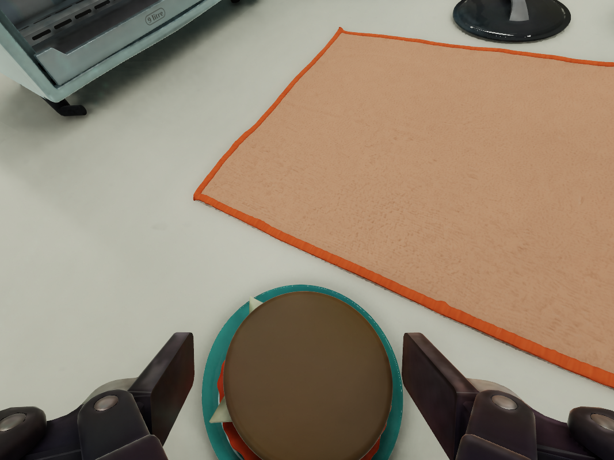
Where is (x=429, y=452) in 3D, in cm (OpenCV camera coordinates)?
(5.5, 10.2, 14.1)

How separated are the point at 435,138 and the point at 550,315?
145 mm

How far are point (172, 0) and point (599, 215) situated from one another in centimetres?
42.3

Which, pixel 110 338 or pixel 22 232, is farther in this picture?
pixel 22 232

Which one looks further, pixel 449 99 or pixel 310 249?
pixel 449 99

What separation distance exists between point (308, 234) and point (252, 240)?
0.040 meters

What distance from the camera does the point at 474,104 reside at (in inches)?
10.49

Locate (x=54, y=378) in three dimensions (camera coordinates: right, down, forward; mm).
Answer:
(-149, 87, 164)

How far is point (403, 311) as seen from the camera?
0.176m

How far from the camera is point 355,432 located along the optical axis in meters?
0.108

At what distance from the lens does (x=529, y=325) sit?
0.166 metres

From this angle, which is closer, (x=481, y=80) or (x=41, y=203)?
(x=41, y=203)

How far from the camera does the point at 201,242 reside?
20.9 cm

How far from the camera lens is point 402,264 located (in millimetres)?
189

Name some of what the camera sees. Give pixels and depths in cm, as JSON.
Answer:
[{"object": "orange towel", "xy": [439, 226], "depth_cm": 20.3}, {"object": "burger patty", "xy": [339, 381], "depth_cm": 11.7}]

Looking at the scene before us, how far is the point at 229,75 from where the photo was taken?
0.326m

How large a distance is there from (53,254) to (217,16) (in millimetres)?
379

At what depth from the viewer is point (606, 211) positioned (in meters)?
0.201
